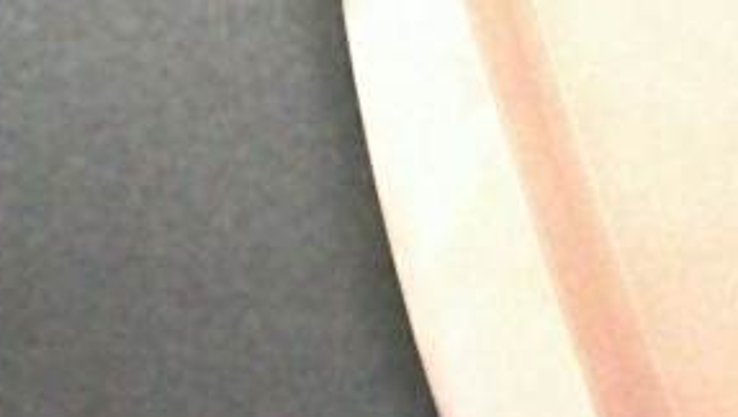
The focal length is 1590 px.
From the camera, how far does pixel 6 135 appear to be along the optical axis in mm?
223

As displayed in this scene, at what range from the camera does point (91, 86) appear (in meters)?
0.22

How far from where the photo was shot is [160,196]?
223 mm

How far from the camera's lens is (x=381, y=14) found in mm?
204

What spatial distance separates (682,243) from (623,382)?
0.068ft

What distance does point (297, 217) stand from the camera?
222 millimetres

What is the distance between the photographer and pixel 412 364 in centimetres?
22.4

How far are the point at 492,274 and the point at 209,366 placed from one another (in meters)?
0.04

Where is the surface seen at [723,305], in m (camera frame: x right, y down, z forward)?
(0.049, 0.013, 0.217)

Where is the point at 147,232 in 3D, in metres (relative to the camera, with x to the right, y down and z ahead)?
(-0.031, 0.003, 0.224)

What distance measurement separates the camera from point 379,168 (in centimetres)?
20.7

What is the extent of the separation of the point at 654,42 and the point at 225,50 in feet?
0.19

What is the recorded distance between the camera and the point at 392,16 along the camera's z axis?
204 millimetres

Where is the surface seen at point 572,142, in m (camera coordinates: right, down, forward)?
(0.028, -0.009, 0.215)

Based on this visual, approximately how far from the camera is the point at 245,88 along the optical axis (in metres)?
0.22
